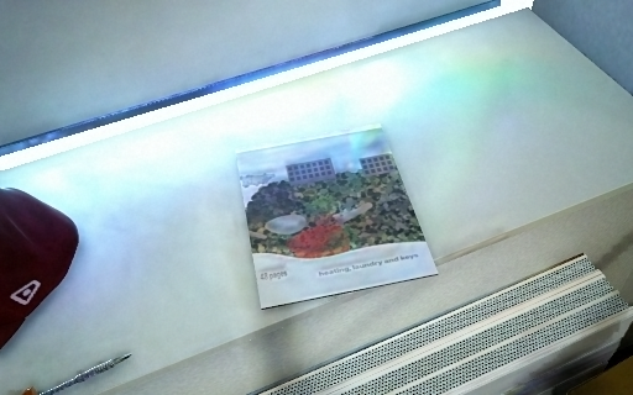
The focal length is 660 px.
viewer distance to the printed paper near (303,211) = 877 mm.
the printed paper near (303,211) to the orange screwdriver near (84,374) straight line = 334 mm.
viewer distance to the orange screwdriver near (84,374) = 721 mm.
